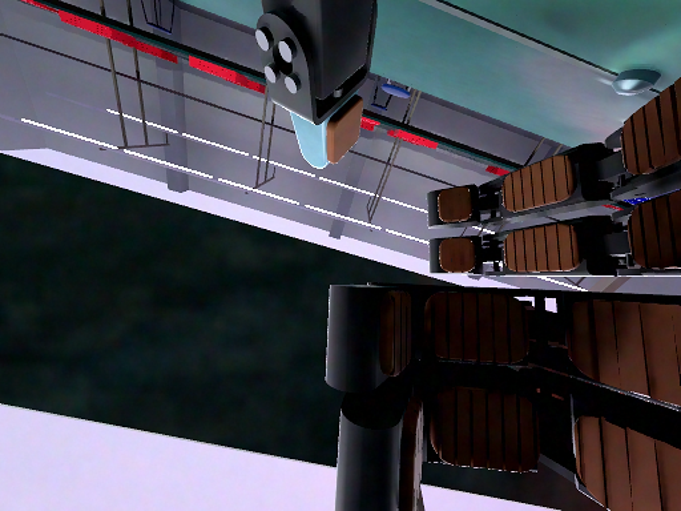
Input: What distance is there between the point at column 115, row 190 and the point at column 257, row 261 in centimeters? Reply in plain English.
Output: Looks like 38.6 centimeters.
Input: What's the camera's distance to the point at column 335, row 140 in centimeters? Reply in plain English.
Output: Somewhere near 7.6 centimeters.
Input: So how far away from us is the point at column 475, row 198 in this picture in centimeters? Reply in plain English.
Output: Approximately 11.2 centimeters.
Input: If you stretched a string from the point at column 475, row 198 straight to the point at column 116, row 204, how long would it be in centimeters? Reply in plain English.
Output: Estimated: 63.9 centimeters.
